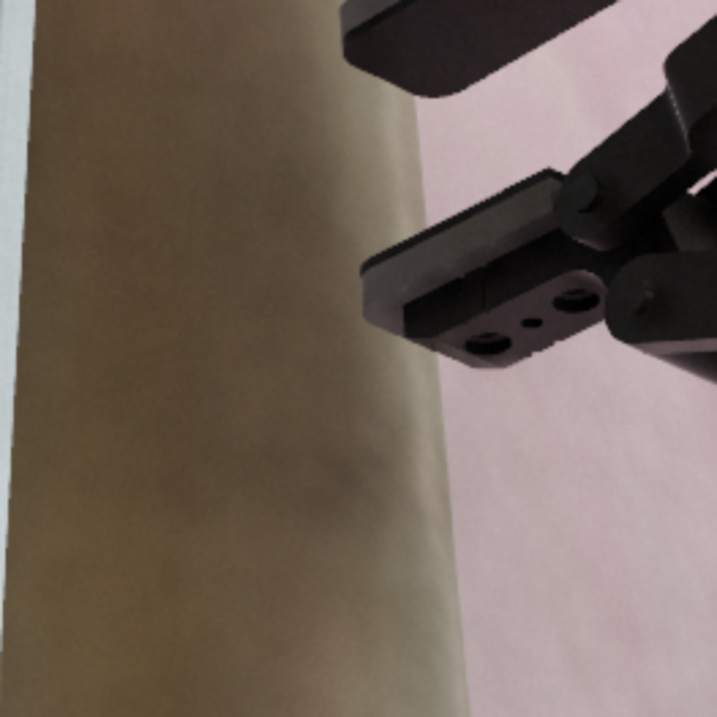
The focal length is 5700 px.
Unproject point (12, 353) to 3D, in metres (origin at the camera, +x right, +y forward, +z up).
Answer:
(-0.048, 0.788, 0.001)

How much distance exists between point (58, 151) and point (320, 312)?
0.150ft

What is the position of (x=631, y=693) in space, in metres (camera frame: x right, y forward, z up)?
(0.043, 0.905, -0.053)

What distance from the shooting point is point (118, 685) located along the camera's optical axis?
79.6cm

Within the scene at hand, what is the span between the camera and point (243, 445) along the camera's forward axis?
0.825 metres

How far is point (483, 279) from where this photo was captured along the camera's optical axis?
758mm

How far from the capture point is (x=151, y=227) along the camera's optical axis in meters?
0.834

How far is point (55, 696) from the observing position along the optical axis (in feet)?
2.592

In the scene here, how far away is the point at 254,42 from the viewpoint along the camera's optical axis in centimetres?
85.8

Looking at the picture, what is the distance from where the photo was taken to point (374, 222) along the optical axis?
857 millimetres

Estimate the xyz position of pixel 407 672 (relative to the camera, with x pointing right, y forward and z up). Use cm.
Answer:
(0.7, 82.3, -4.5)

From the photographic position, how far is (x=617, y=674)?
0.905 meters

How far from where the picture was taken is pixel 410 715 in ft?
2.688
